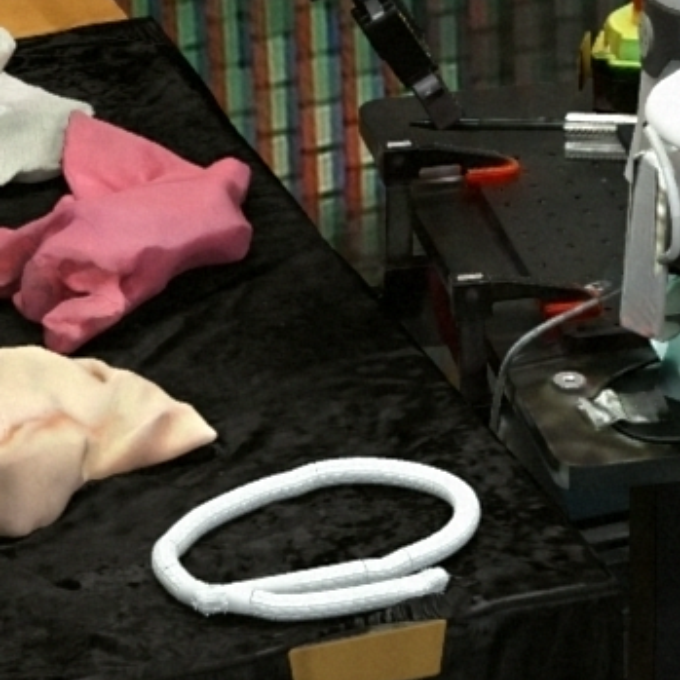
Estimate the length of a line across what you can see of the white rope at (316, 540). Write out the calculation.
Real size ≈ 20.2 cm
Endpoints: (152, 568), (479, 514)
Size in the image = sqrt((479 - 152)^2 + (568 - 514)^2) = 331 px
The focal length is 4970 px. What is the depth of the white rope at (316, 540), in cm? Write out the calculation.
Distance from the camera = focal length * real size / size in the image = 4970 * 20.2 / 331 = 303.3 cm
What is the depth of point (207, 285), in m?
3.348
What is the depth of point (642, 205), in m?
3.128
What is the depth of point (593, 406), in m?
3.213
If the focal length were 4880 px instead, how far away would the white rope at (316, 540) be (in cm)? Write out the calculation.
Distance from the camera = focal length * real size / size in the image = 4880 * 20.2 / 331 = 297.8 cm
